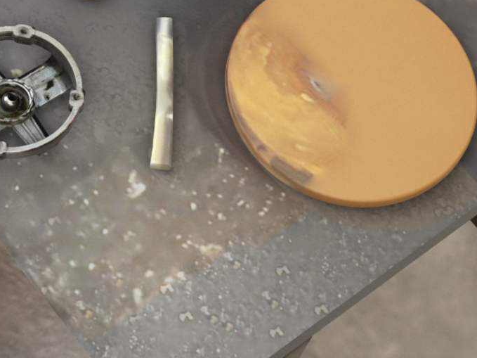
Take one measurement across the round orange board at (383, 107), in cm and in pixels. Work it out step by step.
Real size ≈ 20.1 cm
Edge pixels: (236, 34), (466, 149)
Size in the image = sqrt((466 - 236)^2 + (149 - 34)^2) = 257 px
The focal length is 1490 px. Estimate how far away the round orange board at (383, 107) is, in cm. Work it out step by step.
Depth = focal length * real size / size in the image = 1490 * 20.1 / 257 = 116.5 cm
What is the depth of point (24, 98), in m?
1.138
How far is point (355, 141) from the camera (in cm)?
114.4
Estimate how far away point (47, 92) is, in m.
1.141
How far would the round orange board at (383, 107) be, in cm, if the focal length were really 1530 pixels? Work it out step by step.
Depth = focal length * real size / size in the image = 1530 * 20.1 / 257 = 119.7 cm
